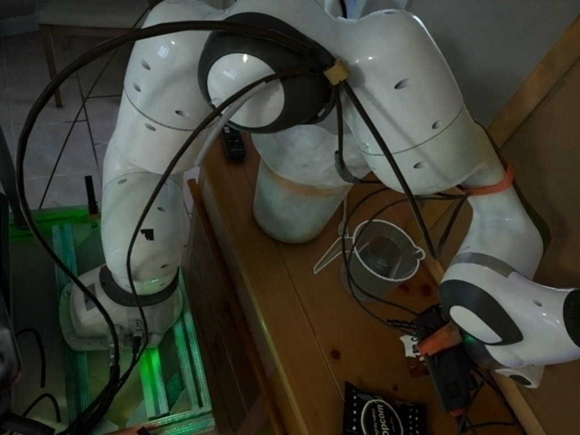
Query: Work out how far point (333, 34) is from the camera's viewpoint. (Unit: centimetres) Round it. Number only.
Result: 42
Query: How far from the camera would you say point (70, 29) is (centimetres)? Round it. Number only.
Result: 198
Query: Point (120, 32) and the white bucket seen at (273, 202): distance (centimetres)? Round it. Number only.
Result: 153
Query: Compute the depth of the white bucket seen at (273, 202) in camera coordinates. (Unit: centimetres) Round it. Number only.
Result: 91
Query: Can you tell me whether point (329, 229) or point (344, 389) is closer to the camera?
Result: point (344, 389)
Query: distance from camera to point (120, 32) (centimetres)? Round it. Number only.
Result: 204
Query: From the viewpoint of this shot, is point (559, 19) under 50 centimetres away? (Y/N)
Result: N
Query: Give me the depth of point (399, 123). (Unit: centimetres) Round it. Number only.
Result: 43
